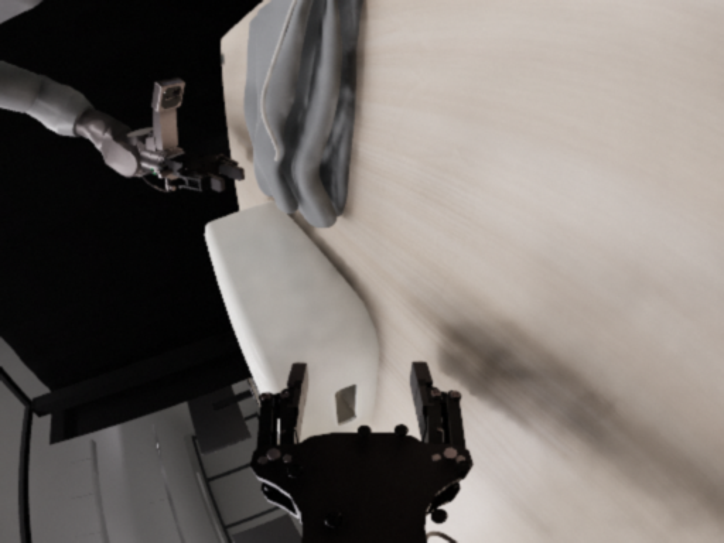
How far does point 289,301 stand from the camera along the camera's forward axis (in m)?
0.247

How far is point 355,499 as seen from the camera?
9.6 cm

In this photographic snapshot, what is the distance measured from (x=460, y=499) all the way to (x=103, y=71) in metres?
1.710

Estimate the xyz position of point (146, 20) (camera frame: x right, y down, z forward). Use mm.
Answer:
(-927, -1079, 852)

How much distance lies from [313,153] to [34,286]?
5.598 ft

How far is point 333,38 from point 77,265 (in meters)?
1.589

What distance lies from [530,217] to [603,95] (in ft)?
0.168

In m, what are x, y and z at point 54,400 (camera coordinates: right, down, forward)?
(-1.627, 0.684, 1.036)

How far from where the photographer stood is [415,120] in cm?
13.9

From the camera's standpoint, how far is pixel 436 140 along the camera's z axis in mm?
132

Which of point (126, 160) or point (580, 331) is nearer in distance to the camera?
point (580, 331)

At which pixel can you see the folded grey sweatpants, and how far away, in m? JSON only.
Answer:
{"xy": [310, 154], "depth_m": 0.181}

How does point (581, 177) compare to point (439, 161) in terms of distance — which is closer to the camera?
point (581, 177)

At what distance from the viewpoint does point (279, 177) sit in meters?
0.204

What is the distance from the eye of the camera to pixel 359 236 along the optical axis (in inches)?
8.79

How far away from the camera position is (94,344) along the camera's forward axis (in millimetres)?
1296

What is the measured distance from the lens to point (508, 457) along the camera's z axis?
147 millimetres

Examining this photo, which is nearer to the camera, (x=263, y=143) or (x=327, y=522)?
(x=327, y=522)
